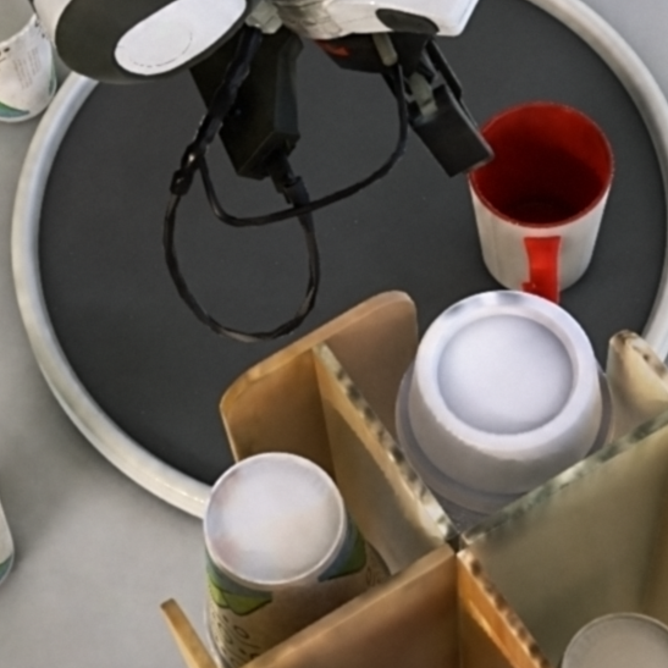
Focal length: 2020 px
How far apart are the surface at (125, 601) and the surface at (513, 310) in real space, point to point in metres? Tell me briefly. About 0.5 m apart.
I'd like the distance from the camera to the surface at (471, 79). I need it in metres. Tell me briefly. It's about 1.4 m away.
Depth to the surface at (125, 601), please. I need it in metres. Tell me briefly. About 1.3 m from the camera.
